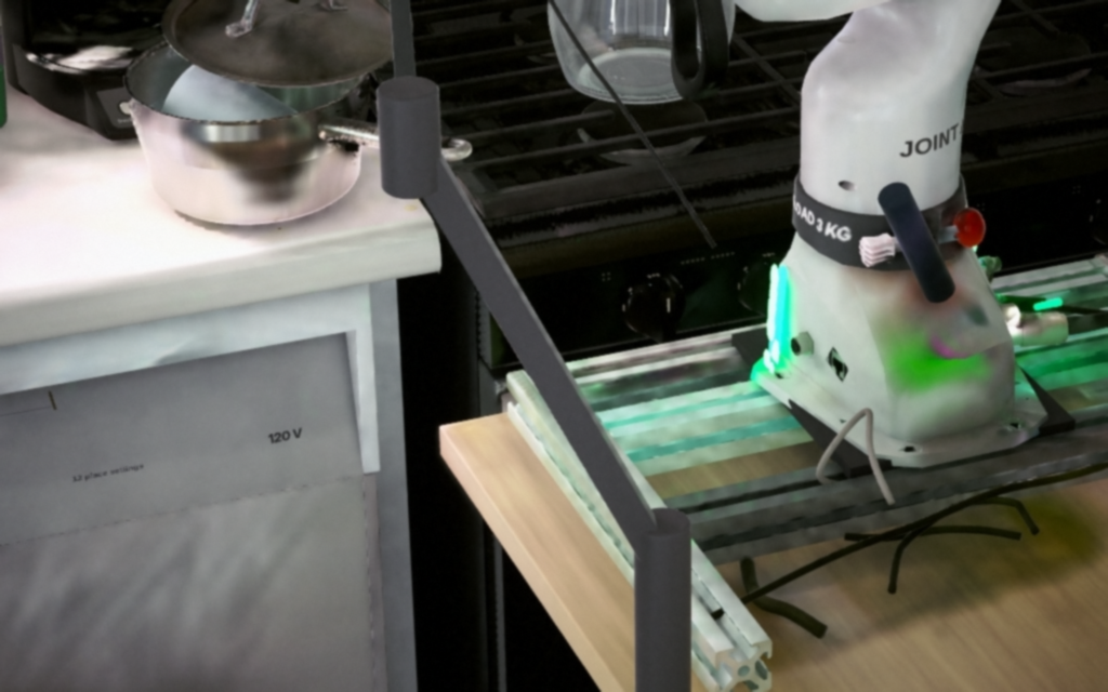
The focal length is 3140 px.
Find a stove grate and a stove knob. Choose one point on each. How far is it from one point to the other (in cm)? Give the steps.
Stove grate: at (482, 196), depth ≈ 238.2 cm
Stove knob: at (657, 310), depth ≈ 242.0 cm
Offset across the image ≈ 16.0 cm
Depth offset = 242.0 - 238.2 = 3.8 cm
Straight-line distance = sqrt(offset across the image^2 + depth offset^2) = sqrt(16.0^2 + 3.8^2) = 16.4 cm
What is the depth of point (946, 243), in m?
2.146
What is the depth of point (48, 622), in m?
2.477
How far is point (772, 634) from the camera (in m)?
2.015
